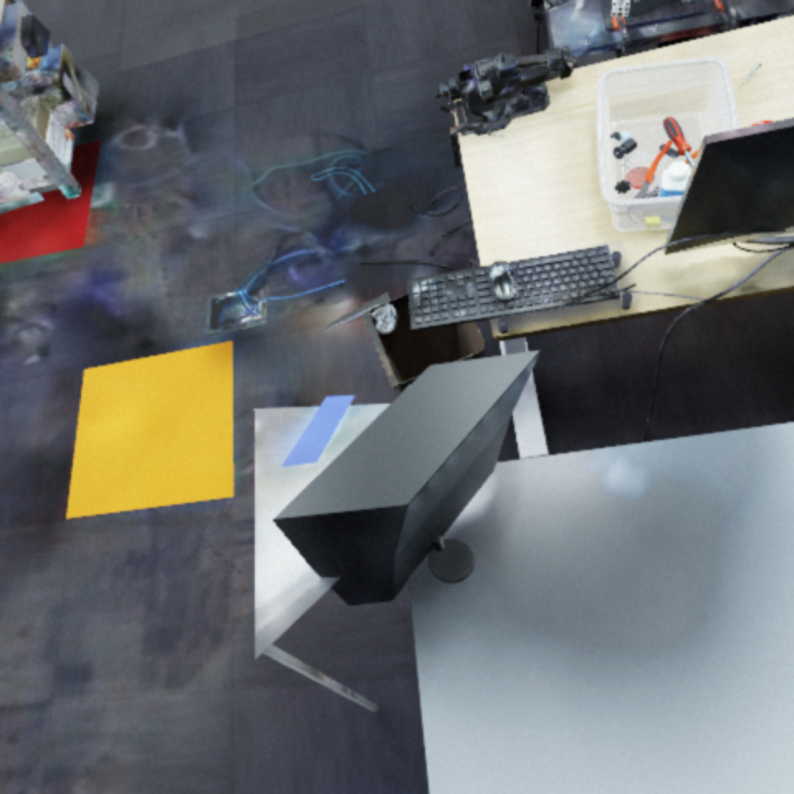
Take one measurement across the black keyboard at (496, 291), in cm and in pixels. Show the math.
Real span ≈ 44.3 cm
Edge pixels: (408, 306), (615, 271)
Span in the image = √((615 − 408)² + (306 − 271)²) = 210 px
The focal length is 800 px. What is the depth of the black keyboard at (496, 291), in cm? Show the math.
Distance from the camera = focal length × real span / span in the image = 800 × 44.3 / 210 = 168.8 cm
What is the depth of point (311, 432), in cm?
158.3
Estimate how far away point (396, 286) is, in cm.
287.3
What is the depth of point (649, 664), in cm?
141.6
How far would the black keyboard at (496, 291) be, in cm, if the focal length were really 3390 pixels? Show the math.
Distance from the camera = focal length × real span / span in the image = 3390 × 44.3 / 210 = 715.1 cm
